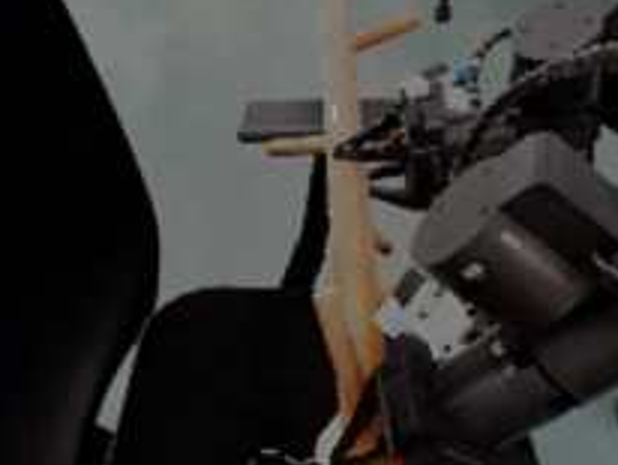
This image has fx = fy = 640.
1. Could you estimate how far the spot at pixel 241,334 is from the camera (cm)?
83.7 cm
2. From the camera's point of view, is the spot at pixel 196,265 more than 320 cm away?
no
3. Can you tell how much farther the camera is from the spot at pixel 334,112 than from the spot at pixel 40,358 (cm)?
11.1 cm
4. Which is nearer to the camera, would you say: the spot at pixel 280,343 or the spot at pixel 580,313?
the spot at pixel 580,313
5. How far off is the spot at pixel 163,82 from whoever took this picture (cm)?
224.4 cm
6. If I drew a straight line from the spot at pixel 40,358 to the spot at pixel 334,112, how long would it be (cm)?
37.4 cm
